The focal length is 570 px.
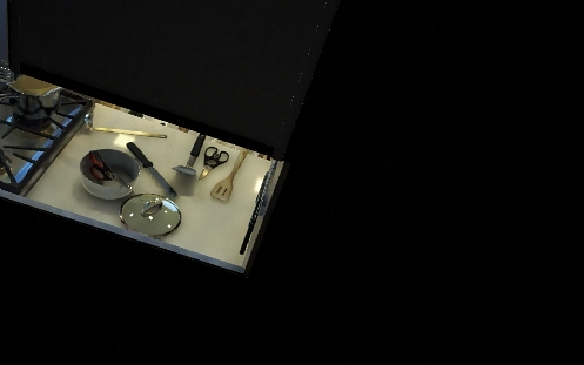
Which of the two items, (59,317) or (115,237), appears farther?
(59,317)

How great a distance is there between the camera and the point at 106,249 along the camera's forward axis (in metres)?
1.539

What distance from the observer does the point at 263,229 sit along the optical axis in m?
1.416

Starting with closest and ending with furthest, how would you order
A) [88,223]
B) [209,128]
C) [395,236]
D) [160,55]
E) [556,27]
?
[556,27] < [160,55] < [209,128] < [395,236] < [88,223]

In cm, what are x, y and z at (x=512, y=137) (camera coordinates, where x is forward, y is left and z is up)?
(115.6, -44.1, 8.9)

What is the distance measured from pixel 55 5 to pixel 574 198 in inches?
44.54

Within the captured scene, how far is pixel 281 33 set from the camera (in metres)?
1.090

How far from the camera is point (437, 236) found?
134.0 centimetres

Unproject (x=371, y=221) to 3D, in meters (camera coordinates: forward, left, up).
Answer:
(1.342, -0.186, -0.090)

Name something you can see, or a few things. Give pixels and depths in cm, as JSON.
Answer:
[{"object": "glass pot lid", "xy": [155, 211], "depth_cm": 170.4}, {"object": "grey bowl", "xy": [108, 190], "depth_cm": 167.5}, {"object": "gas stove", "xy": [85, 102], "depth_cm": 196.9}, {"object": "wooden slotted spatula", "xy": [242, 154], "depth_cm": 205.8}]

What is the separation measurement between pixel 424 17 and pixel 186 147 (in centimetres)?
116.7

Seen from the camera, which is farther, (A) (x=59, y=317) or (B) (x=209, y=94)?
(A) (x=59, y=317)

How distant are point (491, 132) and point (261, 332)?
88.1 cm

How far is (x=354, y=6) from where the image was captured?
3.412ft

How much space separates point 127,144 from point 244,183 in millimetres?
413

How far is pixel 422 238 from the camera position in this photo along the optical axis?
1.352 metres

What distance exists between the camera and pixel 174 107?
4.028ft

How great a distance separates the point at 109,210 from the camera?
5.544 ft
